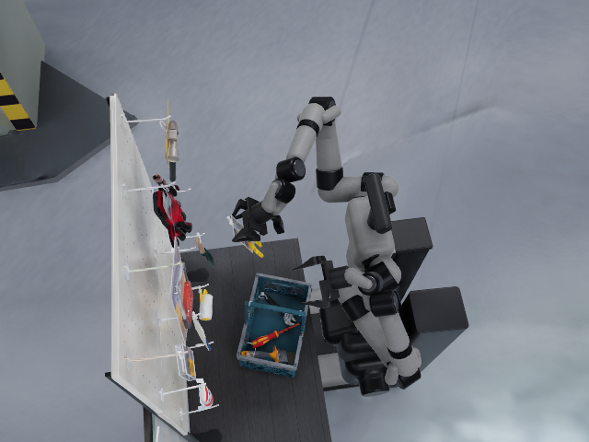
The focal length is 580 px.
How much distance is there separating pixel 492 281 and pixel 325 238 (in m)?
0.920

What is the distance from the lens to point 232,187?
130.47 inches

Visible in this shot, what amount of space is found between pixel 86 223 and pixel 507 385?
2362mm

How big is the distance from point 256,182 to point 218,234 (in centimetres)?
38.4

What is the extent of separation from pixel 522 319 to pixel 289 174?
1.974 m

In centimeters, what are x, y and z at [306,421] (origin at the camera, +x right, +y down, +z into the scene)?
(4.1, 66.7, 192.9)

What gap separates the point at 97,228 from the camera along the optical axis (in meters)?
3.182

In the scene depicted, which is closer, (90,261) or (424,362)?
(424,362)

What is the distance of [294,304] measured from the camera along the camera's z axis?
210.7 centimetres

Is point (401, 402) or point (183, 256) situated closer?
point (183, 256)

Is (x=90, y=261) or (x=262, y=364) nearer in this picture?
(x=262, y=364)

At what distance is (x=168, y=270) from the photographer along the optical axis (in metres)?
1.655

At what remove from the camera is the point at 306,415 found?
76.27 inches

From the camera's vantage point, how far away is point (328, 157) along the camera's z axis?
5.908ft

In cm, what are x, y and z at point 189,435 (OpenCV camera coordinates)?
(-30.8, 62.5, 169.0)

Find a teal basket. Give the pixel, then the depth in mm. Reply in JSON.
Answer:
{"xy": [260, 315], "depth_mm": 2087}

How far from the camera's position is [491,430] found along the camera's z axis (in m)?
2.739

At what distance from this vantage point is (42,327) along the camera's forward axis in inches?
115.33
